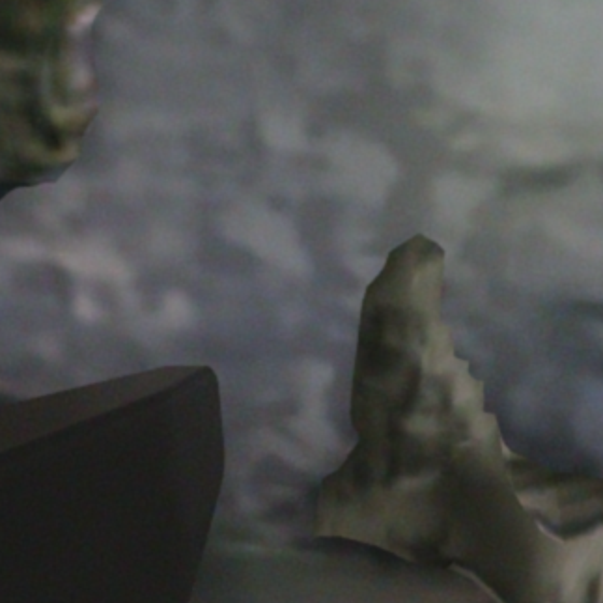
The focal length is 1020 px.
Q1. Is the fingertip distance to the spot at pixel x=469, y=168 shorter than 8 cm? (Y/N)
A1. Y

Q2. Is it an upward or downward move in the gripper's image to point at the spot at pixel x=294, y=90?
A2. up

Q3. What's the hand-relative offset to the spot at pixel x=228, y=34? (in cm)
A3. left by 3 cm, then up by 2 cm, then forward by 4 cm

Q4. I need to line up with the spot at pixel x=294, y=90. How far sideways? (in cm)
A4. left by 2 cm

